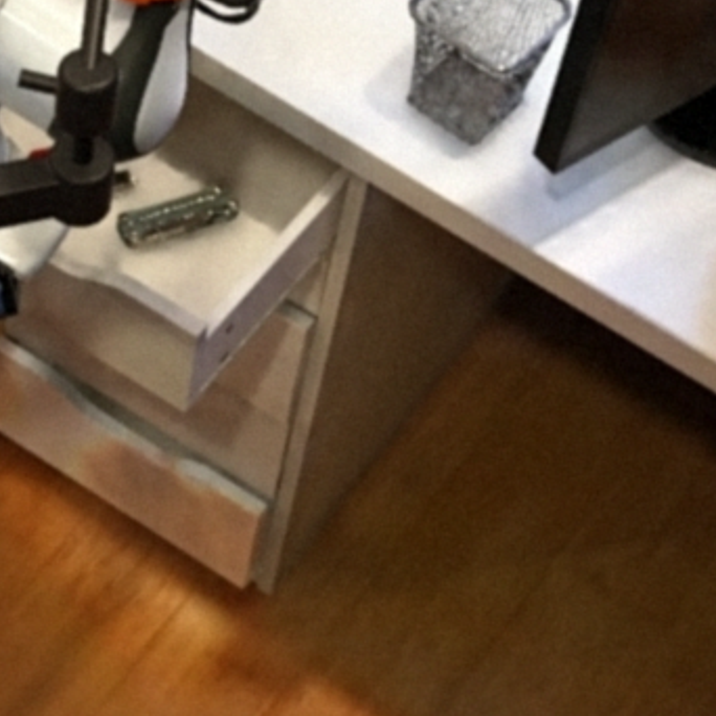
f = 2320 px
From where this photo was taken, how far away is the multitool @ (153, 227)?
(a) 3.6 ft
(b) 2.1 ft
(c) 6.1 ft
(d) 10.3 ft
c
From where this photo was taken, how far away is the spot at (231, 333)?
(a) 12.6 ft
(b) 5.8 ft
b
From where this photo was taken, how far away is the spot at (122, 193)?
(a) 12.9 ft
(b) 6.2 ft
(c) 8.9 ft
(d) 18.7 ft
b
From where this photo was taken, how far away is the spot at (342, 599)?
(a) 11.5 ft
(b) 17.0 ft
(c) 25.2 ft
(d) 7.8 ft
d
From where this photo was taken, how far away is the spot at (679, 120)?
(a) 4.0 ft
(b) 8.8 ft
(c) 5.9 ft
c
